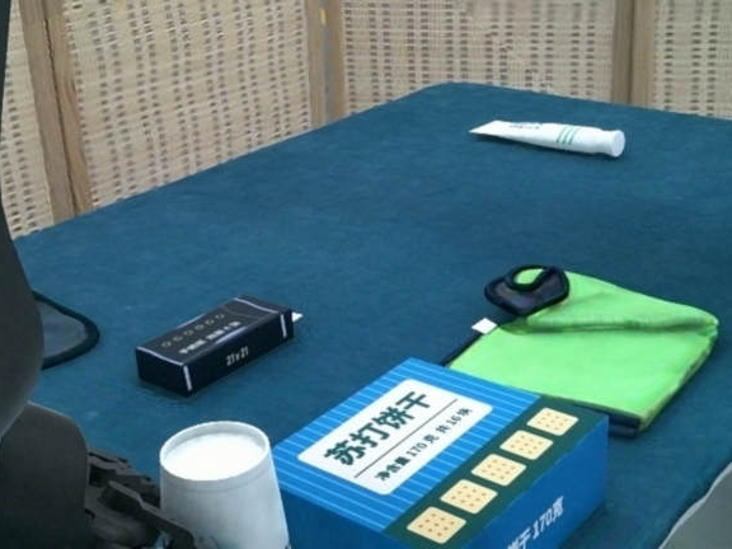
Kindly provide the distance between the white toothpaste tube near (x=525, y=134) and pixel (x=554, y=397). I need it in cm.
60.1 cm

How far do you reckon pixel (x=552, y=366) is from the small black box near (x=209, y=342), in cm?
24.6 cm

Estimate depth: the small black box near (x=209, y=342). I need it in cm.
81.1 cm

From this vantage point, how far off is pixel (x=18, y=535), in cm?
44.2 cm

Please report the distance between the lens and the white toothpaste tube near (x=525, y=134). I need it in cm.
129.1 cm

